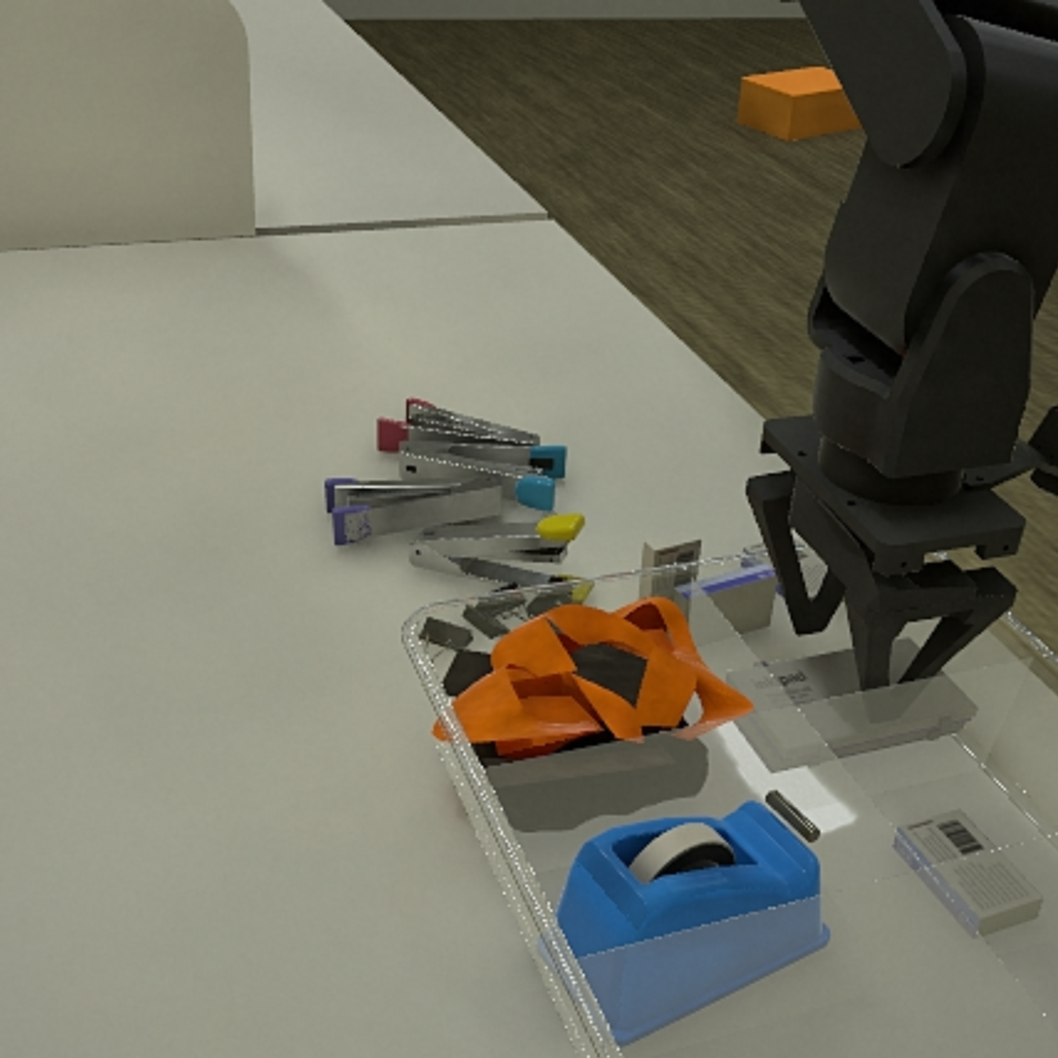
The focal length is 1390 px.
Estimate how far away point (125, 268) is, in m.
1.011
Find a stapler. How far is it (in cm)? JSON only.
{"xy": [392, 434], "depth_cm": 79.6}
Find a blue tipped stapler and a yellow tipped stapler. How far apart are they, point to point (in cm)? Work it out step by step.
Blue tipped stapler: pixel (524, 476), depth ≈ 75.7 cm
Yellow tipped stapler: pixel (439, 543), depth ≈ 69.4 cm
Offset across the image ≈ 5.4 cm
Depth offset = 75.7 − 69.4 = 6.3 cm
Total distance = √(offset across the image² + depth offset²) = √(5.4² + 6.3²) = 8.3 cm
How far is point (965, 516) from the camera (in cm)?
52.5
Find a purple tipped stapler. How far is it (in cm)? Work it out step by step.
Location: (355, 521)
Opposite edges: (327, 511), (502, 508)
Span in pixels = √((502 − 327)² + (511 − 508)²) = 175 px
True span ≈ 9.5 cm
Depth = focal length × true span ÷ span in pixels = 1390 × 9.5 ÷ 175 = 75.5 cm
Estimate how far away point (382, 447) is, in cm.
80.1
